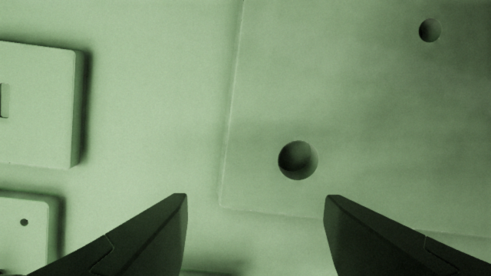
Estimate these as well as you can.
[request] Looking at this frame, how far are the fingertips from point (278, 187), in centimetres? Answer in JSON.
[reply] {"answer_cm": 3.7}
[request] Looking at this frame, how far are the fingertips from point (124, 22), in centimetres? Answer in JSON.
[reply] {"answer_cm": 9.7}
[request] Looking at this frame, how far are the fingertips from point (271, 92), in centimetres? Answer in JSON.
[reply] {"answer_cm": 5.1}
